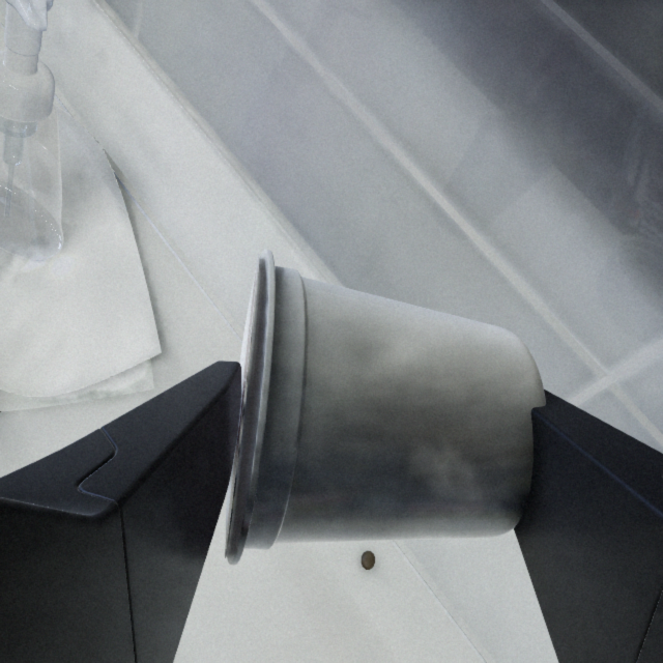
Operator: So how far away from us is the point at (57, 636) in this picture in centimeters? Number only.
Robot: 5.1
Operator: Say how far the point at (358, 450) is from the point at (393, 24). (Unit: centimeters) Number only.
Robot: 30.4
Operator: Is distance camera to the point at (358, 450) smaller than 20 centimetres? Answer yes or no.
Robot: Yes.
Operator: What's the distance from my viewpoint to the point at (393, 24) in centimeters? Number only.
Robot: 33.1
Operator: If I drew a straight line from the point at (541, 309) to the point at (191, 334), how long would it be in centimeters? Number only.
Robot: 26.2
Operator: In this picture, how far from the camera is the point at (462, 58) in centimeters? Number only.
Robot: 31.2
Operator: Report the depth value at the point at (541, 309). (Unit: centimeters) Number only.
Robot: 33.0
Operator: What's the range from the camera to the point at (191, 334) in centimeters? Number only.
Robot: 47.8
